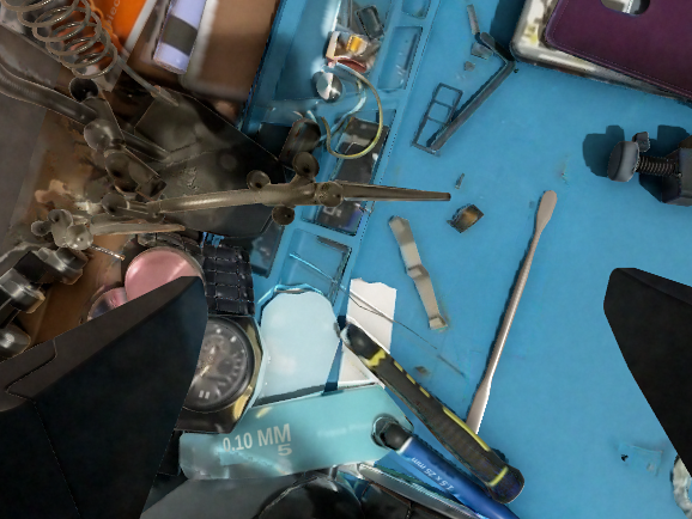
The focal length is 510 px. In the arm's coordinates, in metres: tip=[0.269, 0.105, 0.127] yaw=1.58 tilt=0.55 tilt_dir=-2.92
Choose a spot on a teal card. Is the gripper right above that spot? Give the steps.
Teal card: at (292, 422)
Going straight down, the gripper lands at: (418, 301)
Gap right in the image ~ -0.068 m
Gap up in the image ~ -0.063 m
Image right, in the arm's axes = (cos(yaw), sin(yaw)) = (cos(1.58), sin(1.58)) = (-0.009, 1.000)
Image up, in the arm's axes = (-sin(yaw), cos(yaw)) = (-1.000, -0.009)
Move = gap right * image right + gap up * image up = -0.068 * (-0.009, 1.000) + (-0.063) * (-1.000, -0.009) = (0.064, -0.067) m
Goal = tip + move = (0.269, 0.105) + (0.064, -0.067) = (0.333, 0.038) m
Length of the move = sqrt(0.064**2 + (-0.067)**2) = 0.093 m
Lined up (within 0.02 m)? 0.093 >= 0.02, so no
